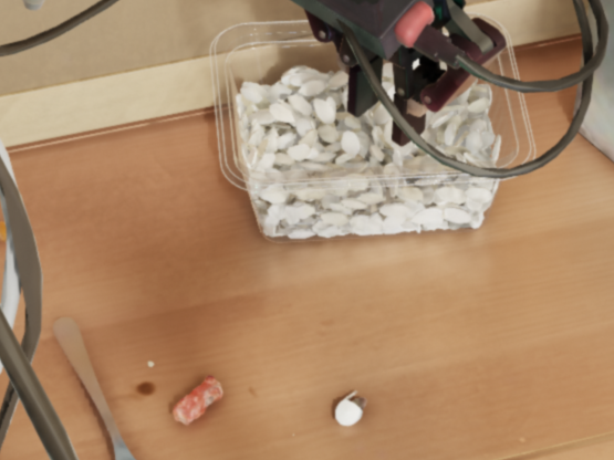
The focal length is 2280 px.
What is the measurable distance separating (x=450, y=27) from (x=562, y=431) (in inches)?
9.08

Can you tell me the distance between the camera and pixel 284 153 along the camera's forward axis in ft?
4.409

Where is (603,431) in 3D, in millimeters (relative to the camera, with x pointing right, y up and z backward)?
(161, -110, -1242)

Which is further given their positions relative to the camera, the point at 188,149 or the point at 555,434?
the point at 188,149

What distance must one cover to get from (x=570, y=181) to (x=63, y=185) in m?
0.304

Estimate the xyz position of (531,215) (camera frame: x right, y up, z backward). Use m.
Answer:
(0.133, 0.009, -1.353)

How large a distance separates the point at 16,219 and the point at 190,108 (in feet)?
2.247

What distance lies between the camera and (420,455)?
123.0cm

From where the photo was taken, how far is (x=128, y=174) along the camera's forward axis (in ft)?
4.505

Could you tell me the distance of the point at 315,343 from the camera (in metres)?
1.283

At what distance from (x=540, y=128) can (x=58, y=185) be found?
0.974ft

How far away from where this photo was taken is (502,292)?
131.1cm

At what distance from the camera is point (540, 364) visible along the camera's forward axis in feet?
4.180

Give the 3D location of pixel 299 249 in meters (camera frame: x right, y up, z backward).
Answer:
(-0.005, -0.011, -1.332)

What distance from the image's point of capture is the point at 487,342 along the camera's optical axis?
50.59 inches

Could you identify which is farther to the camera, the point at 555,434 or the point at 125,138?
the point at 125,138

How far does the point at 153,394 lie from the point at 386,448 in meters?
0.133

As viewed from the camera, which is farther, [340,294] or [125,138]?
[125,138]

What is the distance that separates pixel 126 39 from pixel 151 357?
0.663 feet

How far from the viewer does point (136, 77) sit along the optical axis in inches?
54.05

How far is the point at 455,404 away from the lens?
4.114ft
